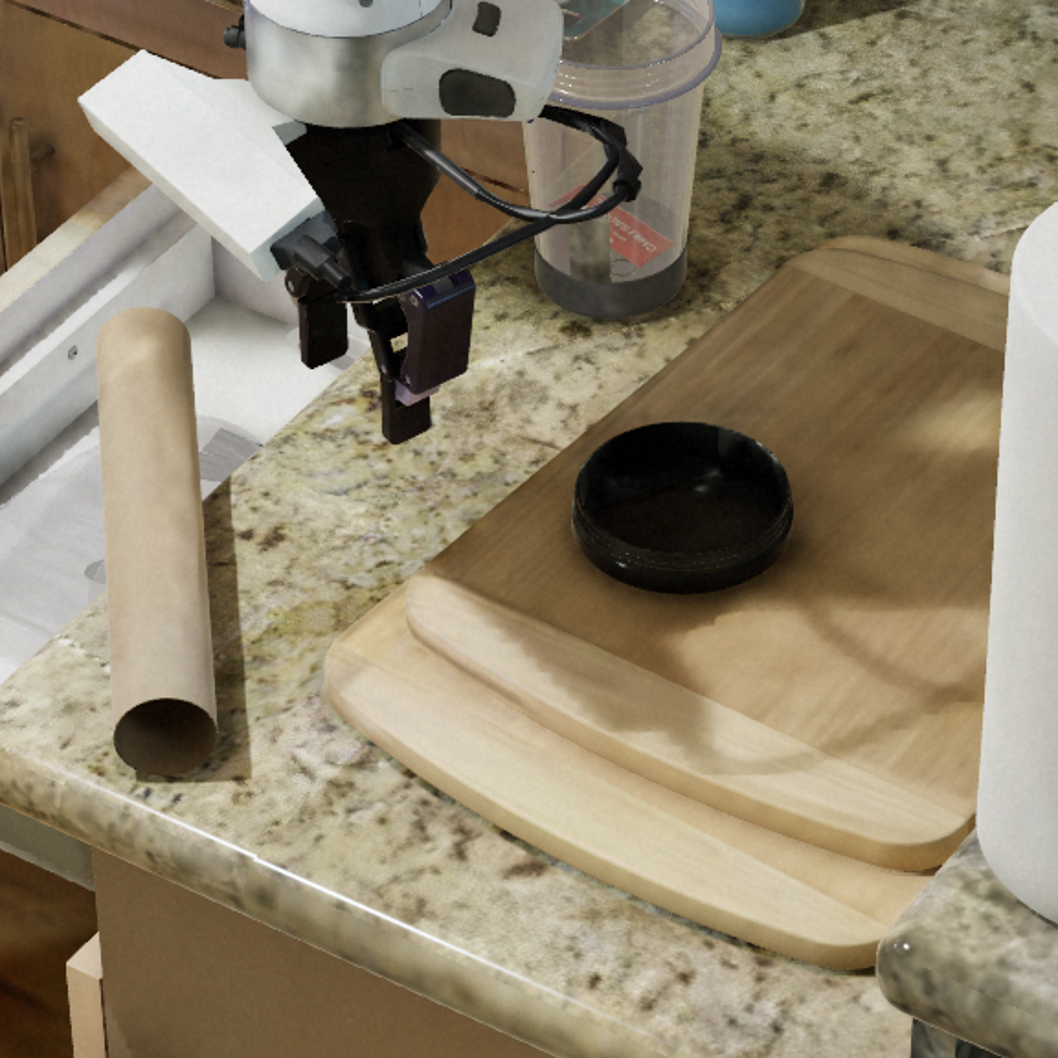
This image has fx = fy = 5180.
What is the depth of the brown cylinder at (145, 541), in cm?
235.5
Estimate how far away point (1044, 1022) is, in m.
1.988
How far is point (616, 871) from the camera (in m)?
2.203
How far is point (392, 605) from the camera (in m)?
2.334
